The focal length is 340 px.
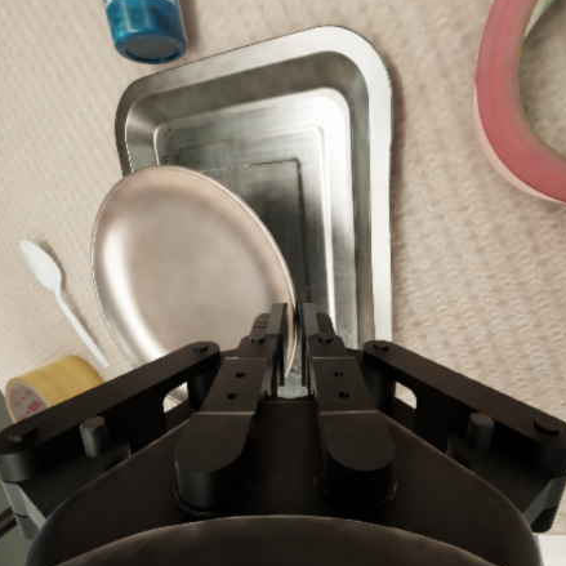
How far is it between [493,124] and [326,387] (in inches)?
4.49

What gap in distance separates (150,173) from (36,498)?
0.467 feet

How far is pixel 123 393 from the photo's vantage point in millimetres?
89

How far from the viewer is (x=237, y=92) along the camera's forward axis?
0.207 meters

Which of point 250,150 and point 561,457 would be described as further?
point 250,150

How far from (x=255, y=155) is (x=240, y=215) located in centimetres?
7.1

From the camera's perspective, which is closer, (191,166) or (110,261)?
(110,261)

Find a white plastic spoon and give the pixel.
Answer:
[36,255]

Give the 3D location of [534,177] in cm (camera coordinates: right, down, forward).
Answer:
(9.1, -3.8, 12.1)

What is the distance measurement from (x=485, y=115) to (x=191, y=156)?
0.585ft

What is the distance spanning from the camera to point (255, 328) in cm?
13.9

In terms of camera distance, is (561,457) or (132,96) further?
(132,96)

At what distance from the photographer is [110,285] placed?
22.0cm

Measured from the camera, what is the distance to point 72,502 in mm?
59

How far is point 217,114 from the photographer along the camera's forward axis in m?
0.223

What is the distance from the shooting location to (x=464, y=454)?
73 millimetres

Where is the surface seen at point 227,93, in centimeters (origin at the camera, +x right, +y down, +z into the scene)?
(-3.1, -11.0, 21.0)

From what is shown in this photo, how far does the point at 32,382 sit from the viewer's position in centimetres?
32.9

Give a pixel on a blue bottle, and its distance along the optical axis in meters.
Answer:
[152, 9], 0.194 meters
